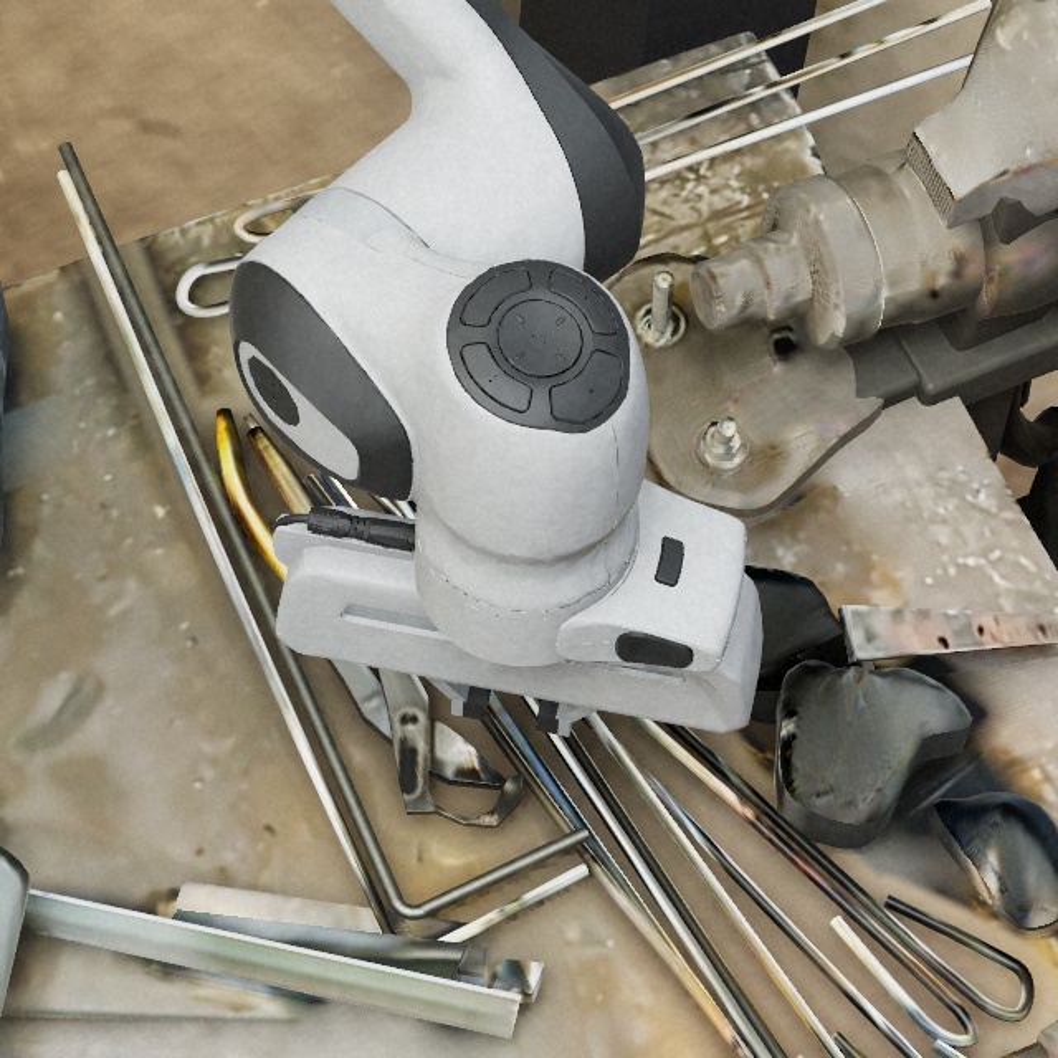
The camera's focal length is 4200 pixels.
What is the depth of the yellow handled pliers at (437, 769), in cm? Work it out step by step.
Real size: about 10.7 cm
Edges: (335, 674), (498, 825)
Size in pixels = sqrt((498 - 335)^2 + (825 - 674)^2) = 222 px
Depth = focal length * real size / size in pixels = 4200 * 10.7 / 222 = 202.4 cm
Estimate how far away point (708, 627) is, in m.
1.66
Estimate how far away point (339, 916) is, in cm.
187.4
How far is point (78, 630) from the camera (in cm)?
194.3
